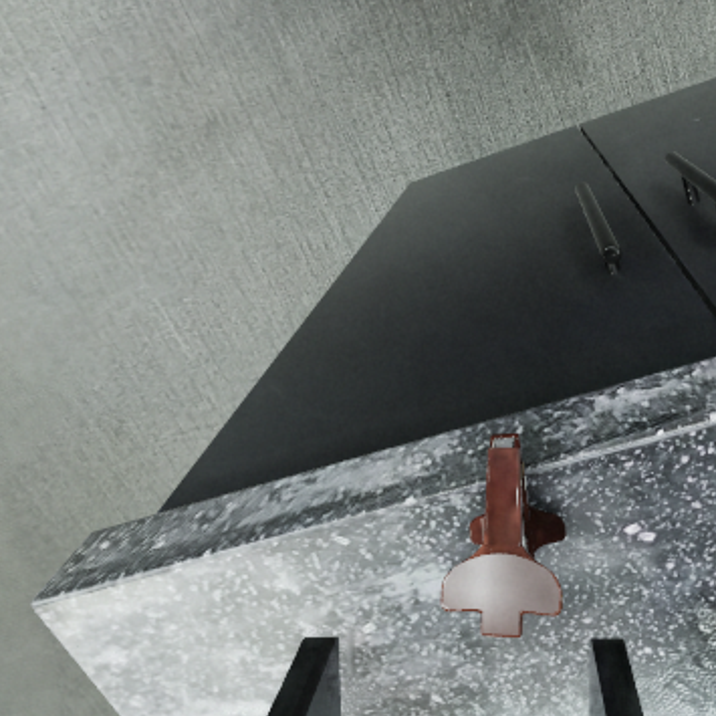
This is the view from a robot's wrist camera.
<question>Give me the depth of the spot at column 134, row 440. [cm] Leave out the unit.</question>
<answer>155</answer>
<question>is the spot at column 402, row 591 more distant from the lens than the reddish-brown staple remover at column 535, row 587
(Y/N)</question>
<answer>Y.</answer>
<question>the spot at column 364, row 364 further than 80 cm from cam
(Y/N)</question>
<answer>N.</answer>
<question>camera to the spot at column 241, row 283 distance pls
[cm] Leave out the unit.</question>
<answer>124</answer>
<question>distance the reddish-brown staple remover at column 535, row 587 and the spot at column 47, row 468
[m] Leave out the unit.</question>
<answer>1.66</answer>
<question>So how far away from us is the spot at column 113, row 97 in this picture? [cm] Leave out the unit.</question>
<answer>109</answer>
